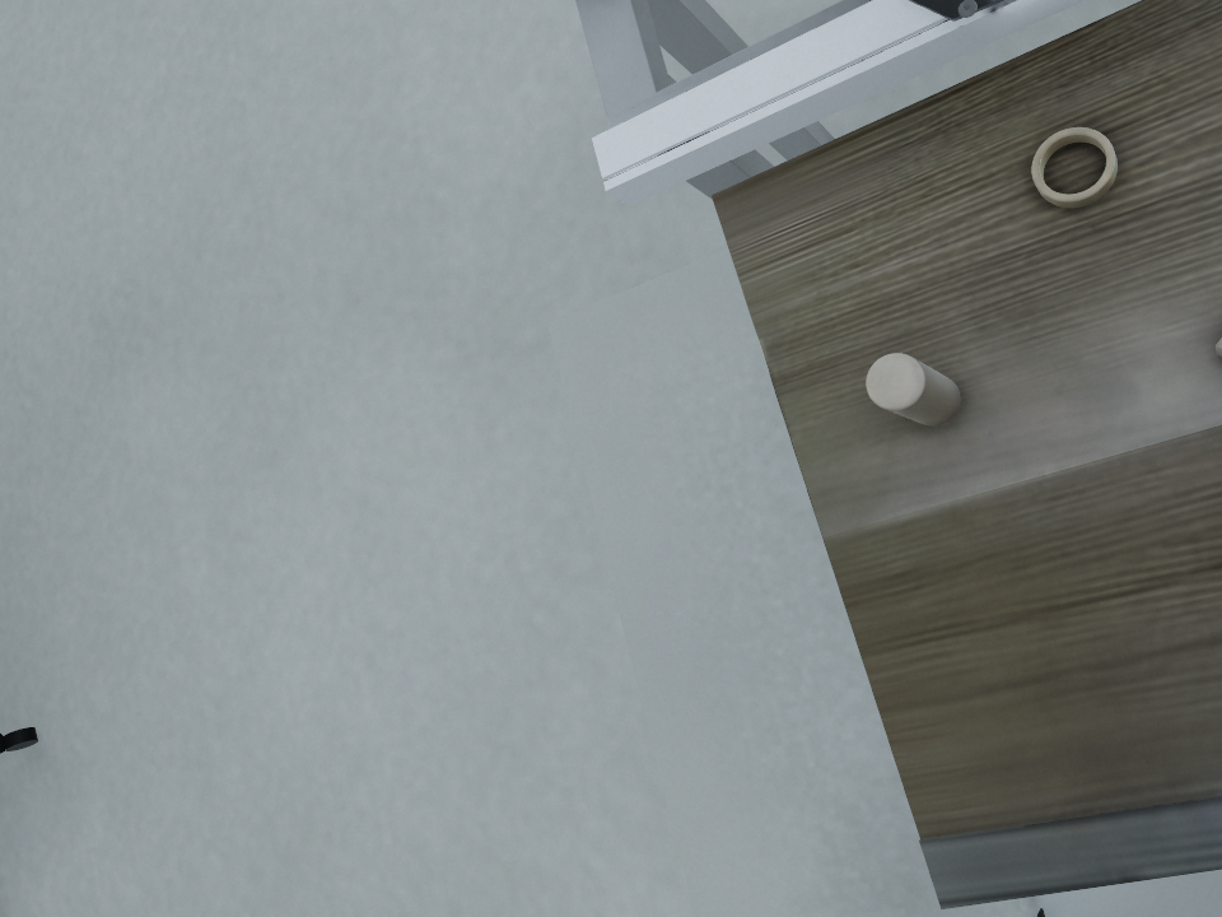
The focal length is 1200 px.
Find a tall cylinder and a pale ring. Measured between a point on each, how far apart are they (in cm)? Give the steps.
Tall cylinder: pixel (923, 386), depth ≈ 60.2 cm
Pale ring: pixel (1105, 185), depth ≈ 63.2 cm
Offset across the image ≈ 15.1 cm
Depth offset = 63.2 - 60.2 = 3.0 cm
Straight-line distance = √(offset across the image² + depth offset²) = √(15.1² + 3.0²) = 15.4 cm
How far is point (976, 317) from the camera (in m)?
0.675
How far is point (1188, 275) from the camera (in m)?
0.621
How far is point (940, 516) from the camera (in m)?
0.679
